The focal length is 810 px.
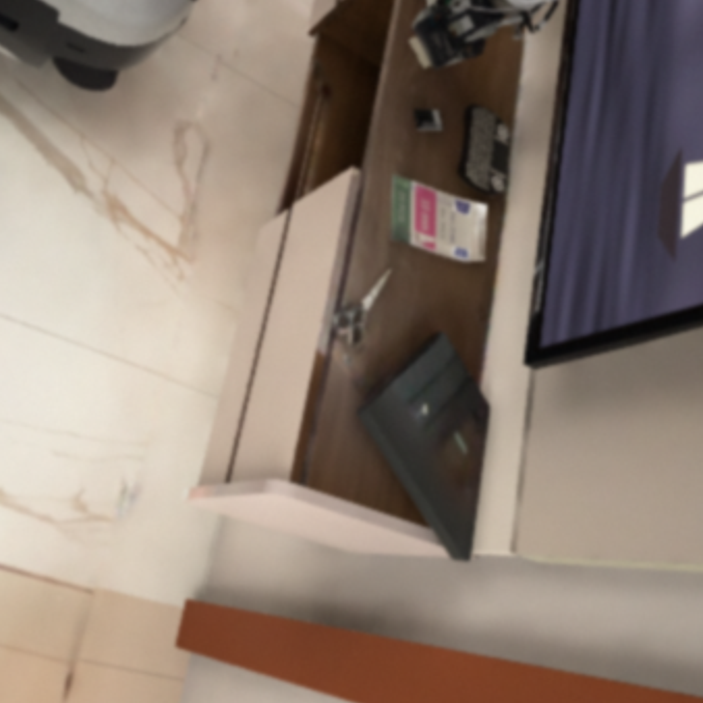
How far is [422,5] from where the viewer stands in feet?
4.383

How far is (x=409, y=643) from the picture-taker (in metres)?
1.175

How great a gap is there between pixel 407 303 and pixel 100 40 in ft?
2.747

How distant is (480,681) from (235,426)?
479 mm

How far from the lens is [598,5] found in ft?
3.996

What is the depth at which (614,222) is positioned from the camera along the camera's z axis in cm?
103.6

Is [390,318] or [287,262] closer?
[390,318]

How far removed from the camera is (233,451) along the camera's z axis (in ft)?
3.887

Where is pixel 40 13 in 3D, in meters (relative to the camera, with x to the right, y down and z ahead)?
(-0.580, -0.629, 1.449)

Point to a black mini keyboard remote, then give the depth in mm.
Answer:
(490, 152), 1334 mm

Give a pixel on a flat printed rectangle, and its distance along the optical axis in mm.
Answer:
(442, 227), 1265 mm

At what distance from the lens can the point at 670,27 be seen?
1076 millimetres

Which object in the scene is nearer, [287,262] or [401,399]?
[401,399]

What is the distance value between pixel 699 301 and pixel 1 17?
1322 millimetres

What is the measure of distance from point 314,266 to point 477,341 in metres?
0.281

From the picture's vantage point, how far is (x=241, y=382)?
1246mm

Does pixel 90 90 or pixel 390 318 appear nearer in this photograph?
pixel 390 318

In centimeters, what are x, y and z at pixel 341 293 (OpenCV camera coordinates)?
(-1.9, -8.0, 113.5)

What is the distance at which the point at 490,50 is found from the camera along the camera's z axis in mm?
1416
